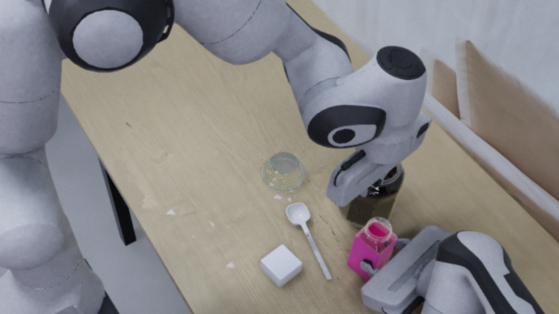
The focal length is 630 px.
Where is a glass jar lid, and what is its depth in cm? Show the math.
Position in the image: (288, 171)
Endpoints: (269, 158), (298, 187)
Apparent size = √((298 - 269)² + (187 - 158)²) = 41 px
Physical size ≈ 8.5 cm
Distance = focal length × physical size / apparent size = 630 × 8.5 / 41 = 130.6 cm
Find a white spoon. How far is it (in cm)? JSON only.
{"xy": [296, 217], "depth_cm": 125.8}
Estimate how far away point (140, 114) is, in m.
1.42
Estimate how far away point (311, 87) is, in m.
0.89
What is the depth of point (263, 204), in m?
1.28
